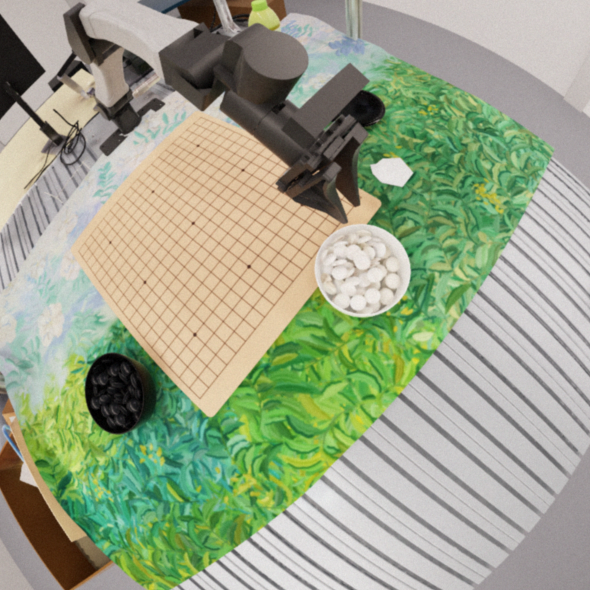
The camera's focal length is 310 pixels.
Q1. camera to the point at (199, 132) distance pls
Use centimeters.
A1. 58.1

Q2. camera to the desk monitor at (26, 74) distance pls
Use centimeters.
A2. 53.3

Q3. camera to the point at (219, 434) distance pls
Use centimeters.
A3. 41.3

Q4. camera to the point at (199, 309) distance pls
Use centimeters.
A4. 46.7

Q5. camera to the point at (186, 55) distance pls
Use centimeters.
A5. 23.3

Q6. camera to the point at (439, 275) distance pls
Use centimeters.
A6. 43.1

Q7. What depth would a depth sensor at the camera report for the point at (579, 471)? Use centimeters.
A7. 81.4

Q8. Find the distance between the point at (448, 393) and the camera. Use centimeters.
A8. 38.5

